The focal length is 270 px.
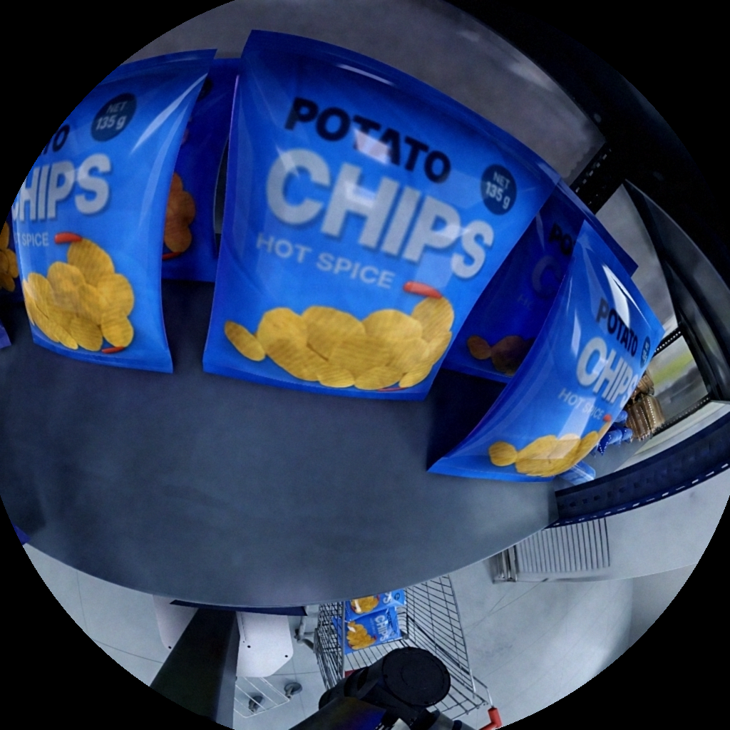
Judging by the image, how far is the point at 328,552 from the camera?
16.2cm

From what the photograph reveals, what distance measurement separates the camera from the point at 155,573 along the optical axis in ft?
0.338

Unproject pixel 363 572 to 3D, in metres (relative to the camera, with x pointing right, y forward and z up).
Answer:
(-0.001, 0.160, -0.157)

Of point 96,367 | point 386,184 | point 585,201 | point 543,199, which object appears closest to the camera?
point 386,184

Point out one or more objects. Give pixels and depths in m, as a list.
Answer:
- blue packet [301, 293]: 0.135 m
- metal shelf rack [585, 502]: 0.228 m
- shopping cart [405, 637]: 0.655 m

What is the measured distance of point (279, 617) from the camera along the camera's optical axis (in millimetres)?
624

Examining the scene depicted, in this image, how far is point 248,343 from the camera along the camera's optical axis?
16.2 centimetres

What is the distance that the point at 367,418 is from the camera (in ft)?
0.755

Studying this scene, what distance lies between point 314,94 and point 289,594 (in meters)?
0.296

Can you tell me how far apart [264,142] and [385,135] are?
0.189 feet

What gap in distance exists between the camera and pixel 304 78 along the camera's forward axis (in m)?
0.072

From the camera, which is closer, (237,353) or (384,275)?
(384,275)

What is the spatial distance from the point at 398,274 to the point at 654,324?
0.275 meters

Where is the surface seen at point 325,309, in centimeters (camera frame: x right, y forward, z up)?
(-2.1, 14.1, 3.0)

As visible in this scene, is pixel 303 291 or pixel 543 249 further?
pixel 543 249

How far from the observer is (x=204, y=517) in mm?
142

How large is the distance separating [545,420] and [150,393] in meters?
0.308

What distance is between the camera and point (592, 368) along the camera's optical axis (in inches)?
5.57
